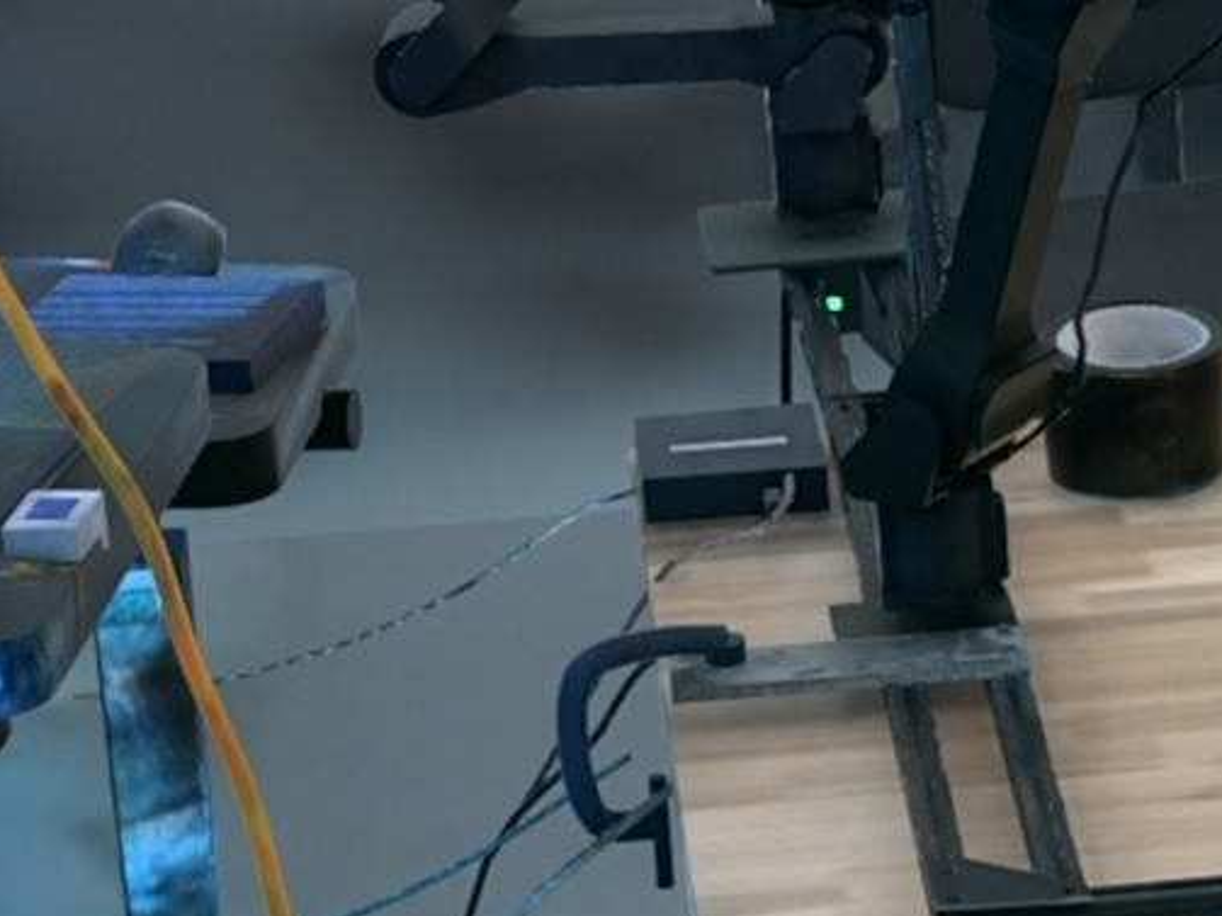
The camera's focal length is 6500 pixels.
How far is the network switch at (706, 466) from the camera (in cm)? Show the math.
True size ≈ 10.7 cm
Edge pixels: (636, 472), (825, 456)
Size in pixels = √((825 - 636)² + (472 - 456)²) = 190 px
Distance = focal length × true size / size in pixels = 6500 × 10.7 / 190 = 366.1 cm
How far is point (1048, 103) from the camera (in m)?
3.27
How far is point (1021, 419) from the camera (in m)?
3.38
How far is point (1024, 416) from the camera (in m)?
3.38
